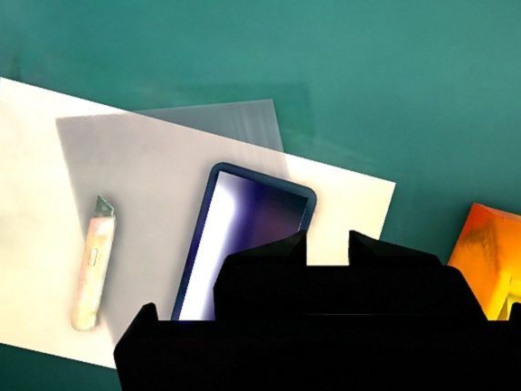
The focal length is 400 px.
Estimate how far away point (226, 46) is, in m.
0.293
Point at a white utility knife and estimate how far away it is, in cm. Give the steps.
Pixel: (99, 249)
Endpoints: (81, 331), (107, 202)
Apparent size = √((107 − 81)² + (331 − 202)²) = 132 px
Actual size ≈ 10.5 cm
Depth = focal length × actual size ÷ apparent size = 400 × 10.5 ÷ 132 = 31.8 cm
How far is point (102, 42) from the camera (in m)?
0.291
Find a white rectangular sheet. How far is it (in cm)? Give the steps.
Pixel: (24, 133)
Endpoints: (43, 352), (53, 91)
Apparent size = √((53 − 43)² + (352 − 91)²) = 261 px
Actual size ≈ 21.0 cm
Depth = focal length × actual size ÷ apparent size = 400 × 21.0 ÷ 261 = 32.2 cm
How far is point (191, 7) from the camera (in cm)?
28.8
